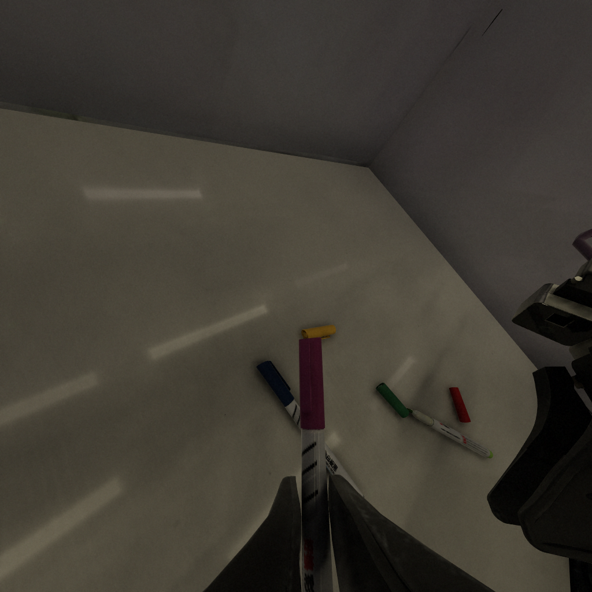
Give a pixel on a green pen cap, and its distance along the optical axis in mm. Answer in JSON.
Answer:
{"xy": [386, 395], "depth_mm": 225}

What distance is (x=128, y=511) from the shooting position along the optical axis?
117 millimetres

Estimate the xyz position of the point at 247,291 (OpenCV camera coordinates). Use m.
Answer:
(-0.052, -0.005, 0.222)

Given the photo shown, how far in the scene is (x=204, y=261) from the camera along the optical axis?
0.708ft

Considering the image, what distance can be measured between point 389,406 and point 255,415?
0.508 feet

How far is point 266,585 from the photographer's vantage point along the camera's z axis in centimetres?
3.1

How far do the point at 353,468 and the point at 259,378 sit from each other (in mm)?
116

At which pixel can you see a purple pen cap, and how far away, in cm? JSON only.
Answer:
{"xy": [314, 389], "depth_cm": 9.3}

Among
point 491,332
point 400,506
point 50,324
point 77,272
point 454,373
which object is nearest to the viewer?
point 50,324

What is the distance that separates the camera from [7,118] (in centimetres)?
19.5

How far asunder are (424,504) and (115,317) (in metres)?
0.32

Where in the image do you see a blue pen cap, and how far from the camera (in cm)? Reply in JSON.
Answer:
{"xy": [276, 381], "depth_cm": 17.7}

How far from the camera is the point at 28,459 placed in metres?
0.11

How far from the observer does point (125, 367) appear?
14.7 cm

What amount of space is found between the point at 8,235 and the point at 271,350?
0.720ft

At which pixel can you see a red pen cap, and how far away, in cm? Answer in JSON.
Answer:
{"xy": [461, 404], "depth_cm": 27.1}

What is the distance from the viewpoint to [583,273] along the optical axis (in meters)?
0.16

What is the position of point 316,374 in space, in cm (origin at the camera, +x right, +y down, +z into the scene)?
(1.0, 3.7, 9.6)

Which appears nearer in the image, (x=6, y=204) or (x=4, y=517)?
(x=4, y=517)

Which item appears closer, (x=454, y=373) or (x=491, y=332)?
(x=454, y=373)

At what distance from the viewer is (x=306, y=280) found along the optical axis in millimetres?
269
